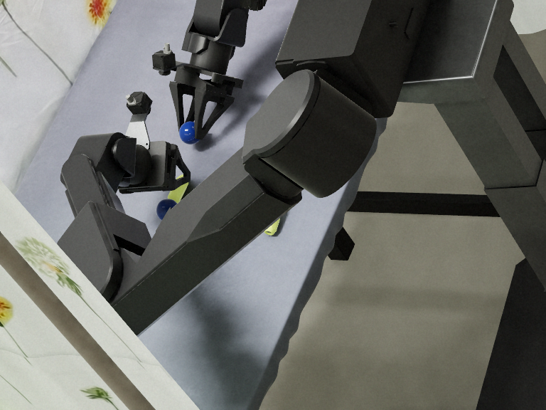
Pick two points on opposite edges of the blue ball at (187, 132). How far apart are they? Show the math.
Actual size: about 3.3 cm
Edge pixels: (184, 123), (191, 144)
Size in pixels = sqrt((191 - 184)^2 + (144 - 123)^2) = 22 px
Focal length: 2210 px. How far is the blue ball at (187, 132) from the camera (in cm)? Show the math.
Distance = focal length * actual size / size in pixels = 2210 * 3.3 / 22 = 331.5 cm
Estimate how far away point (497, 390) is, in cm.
342.6
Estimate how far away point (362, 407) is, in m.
3.85
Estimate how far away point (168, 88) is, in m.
3.44
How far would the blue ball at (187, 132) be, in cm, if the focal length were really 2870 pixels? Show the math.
Distance = focal length * actual size / size in pixels = 2870 * 3.3 / 22 = 430.5 cm
